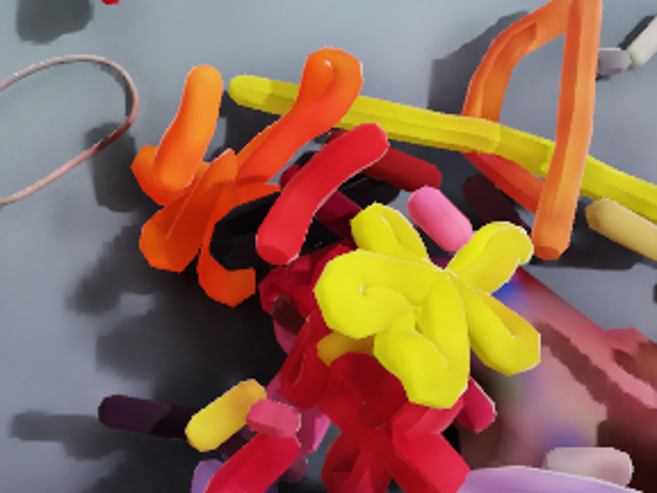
Input: What distance separates the spot at x=591, y=341 from the camera?
(A) 6.6 cm
(B) 10.6 cm
(C) 17.2 cm
Output: (C) 17.2 cm
Input: Which of the bright yellow flower at x=420, y=316 and the orange flower at x=229, y=176 is the camera farther from?
(A) the orange flower
(B) the bright yellow flower
Output: (A) the orange flower
Input: What's the z-distance of the spot at x=304, y=325 from the camera?
(A) 32.5 cm
(B) 68.8 cm
(C) 15.3 cm
Output: (C) 15.3 cm
Input: distance from camera to the spot at x=23, y=138?
(A) 13.0 cm
(B) 20.8 cm
(C) 33.3 cm
Output: (B) 20.8 cm
